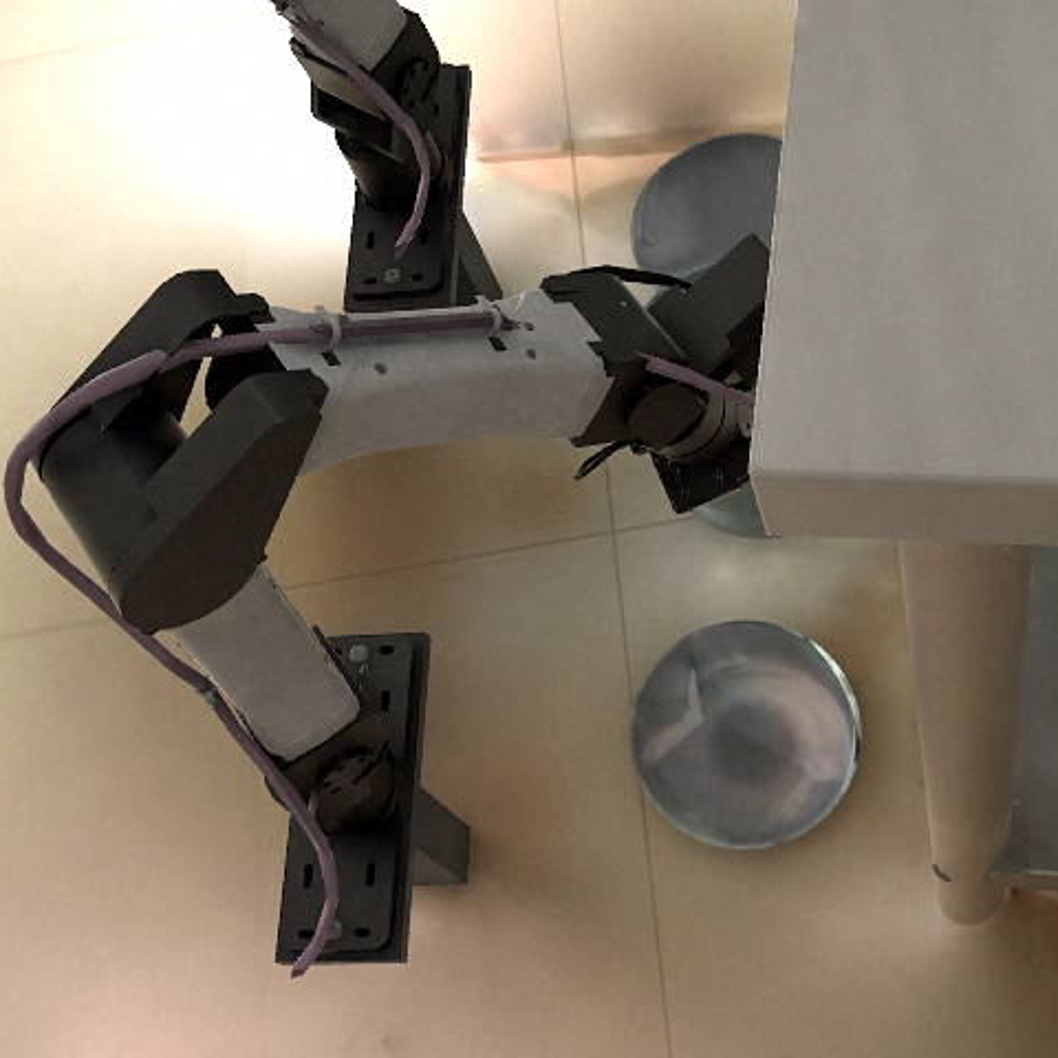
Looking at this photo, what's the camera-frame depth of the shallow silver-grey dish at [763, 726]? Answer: 4.0 ft
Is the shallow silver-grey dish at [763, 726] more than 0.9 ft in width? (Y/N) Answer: N
